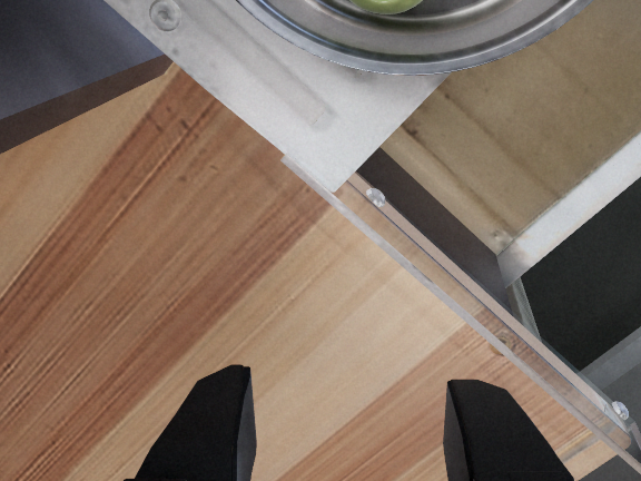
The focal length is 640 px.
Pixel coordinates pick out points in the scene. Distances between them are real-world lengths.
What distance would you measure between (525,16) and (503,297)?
0.440 ft

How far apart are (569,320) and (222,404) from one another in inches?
28.77

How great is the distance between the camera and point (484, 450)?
0.115 metres

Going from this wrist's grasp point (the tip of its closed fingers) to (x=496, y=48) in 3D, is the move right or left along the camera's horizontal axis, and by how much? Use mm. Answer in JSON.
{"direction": "right", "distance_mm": 28}

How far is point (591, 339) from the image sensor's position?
0.788m

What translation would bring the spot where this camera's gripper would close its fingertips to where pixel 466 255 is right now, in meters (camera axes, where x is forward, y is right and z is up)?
(0.096, 0.050, 0.033)

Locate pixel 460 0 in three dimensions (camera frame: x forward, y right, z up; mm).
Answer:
(149, 33, 57)

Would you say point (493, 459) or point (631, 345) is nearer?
point (493, 459)

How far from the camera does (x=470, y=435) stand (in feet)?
0.394

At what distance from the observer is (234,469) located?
11.8 centimetres

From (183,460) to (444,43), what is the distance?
0.327 feet

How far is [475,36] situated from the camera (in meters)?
0.135

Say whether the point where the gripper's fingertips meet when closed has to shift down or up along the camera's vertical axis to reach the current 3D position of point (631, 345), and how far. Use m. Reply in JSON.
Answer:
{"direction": "down", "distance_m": 0.058}

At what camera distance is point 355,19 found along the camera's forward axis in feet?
0.502

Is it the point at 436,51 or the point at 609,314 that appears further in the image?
the point at 609,314

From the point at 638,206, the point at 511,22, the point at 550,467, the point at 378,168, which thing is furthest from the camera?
the point at 638,206

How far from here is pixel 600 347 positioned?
79.1cm

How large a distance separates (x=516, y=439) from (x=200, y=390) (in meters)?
0.066

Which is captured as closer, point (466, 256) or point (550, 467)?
point (550, 467)

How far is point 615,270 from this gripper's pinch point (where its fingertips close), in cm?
69.0

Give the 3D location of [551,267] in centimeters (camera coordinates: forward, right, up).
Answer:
(75.5, 28.0, -3.3)

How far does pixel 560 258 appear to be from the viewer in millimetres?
749

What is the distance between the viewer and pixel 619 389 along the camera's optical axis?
22.54 inches

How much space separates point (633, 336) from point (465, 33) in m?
0.521

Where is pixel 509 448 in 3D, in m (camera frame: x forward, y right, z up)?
(0.116, 0.035, -0.038)

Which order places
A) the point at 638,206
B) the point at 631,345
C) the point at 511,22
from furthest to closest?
the point at 638,206 > the point at 631,345 > the point at 511,22

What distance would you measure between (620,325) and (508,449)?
0.745 metres
